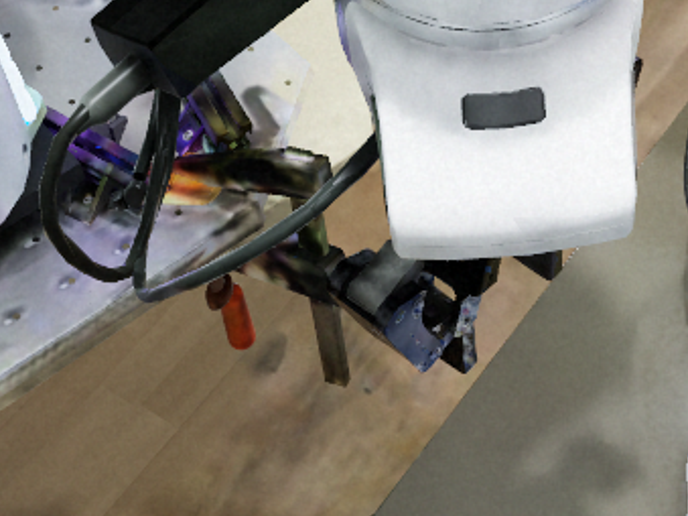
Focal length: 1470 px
Need depth of the spot at pixel <551, 210> from the camera.
A. 3.7 ft
B. 1.2 ft
C. 6.5 ft
D. 2.1 ft
B
How much distance separates the camera from the spot at pixel <151, 344>?
A. 6.3 ft
B. 4.2 ft
A
Estimate depth: the spot at pixel <283, 502>.
A. 3.7 ft
B. 2.4 ft
C. 5.8 ft
C
How far is the spot at pixel <337, 216> from where the picture was taken?
A. 4.4 ft
B. 2.9 ft
C. 10.1 ft
D. 6.7 ft
D
Find the depth of the spot at pixel <433, 429>.
A. 6.0 ft
B. 11.0 ft
A
Tell me how much more distant the spot at pixel <191, 458> is than the spot at pixel <382, 277>.
A. 4.4 ft
B. 6.9 ft
C. 1.8 ft
D. 2.8 ft
A
Estimate how far the spot at pixel <433, 429> lies from the spot at pixel <283, 502> in the physical scene.
A. 0.7 ft
B. 0.4 ft
C. 0.2 ft
D. 1.2 ft
A
Measure how far the spot at pixel <151, 344> and the spot at pixel <337, 216> are from each other.
A. 1.6 ft
B. 1.0 ft
B
